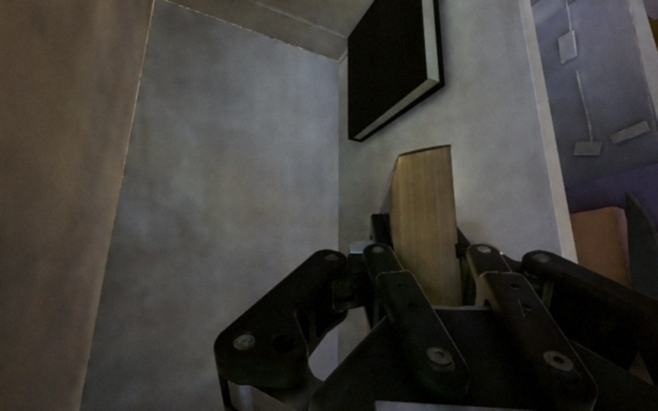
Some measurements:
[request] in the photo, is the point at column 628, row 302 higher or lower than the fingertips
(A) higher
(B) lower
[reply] (B) lower
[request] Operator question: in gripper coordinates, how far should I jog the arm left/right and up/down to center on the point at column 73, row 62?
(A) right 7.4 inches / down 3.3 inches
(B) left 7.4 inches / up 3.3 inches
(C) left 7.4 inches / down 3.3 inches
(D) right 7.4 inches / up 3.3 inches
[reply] (B) left 7.4 inches / up 3.3 inches
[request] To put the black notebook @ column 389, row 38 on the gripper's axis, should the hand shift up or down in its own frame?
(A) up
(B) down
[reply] (A) up
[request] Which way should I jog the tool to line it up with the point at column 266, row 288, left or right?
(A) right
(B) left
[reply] (B) left
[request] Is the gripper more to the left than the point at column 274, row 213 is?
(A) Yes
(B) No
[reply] (B) No
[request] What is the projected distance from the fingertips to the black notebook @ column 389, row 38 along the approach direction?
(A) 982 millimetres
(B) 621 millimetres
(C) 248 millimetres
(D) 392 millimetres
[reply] (C) 248 millimetres
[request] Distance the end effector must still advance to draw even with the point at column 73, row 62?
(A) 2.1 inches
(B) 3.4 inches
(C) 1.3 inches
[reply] (C) 1.3 inches
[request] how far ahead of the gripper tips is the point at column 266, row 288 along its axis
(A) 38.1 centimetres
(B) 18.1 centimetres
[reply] (B) 18.1 centimetres
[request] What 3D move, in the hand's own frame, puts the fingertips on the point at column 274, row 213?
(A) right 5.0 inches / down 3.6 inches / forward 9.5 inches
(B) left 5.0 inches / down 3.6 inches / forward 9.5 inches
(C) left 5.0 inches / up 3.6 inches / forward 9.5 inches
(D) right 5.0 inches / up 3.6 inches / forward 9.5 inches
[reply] (B) left 5.0 inches / down 3.6 inches / forward 9.5 inches
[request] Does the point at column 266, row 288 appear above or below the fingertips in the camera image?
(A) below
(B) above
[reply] (A) below
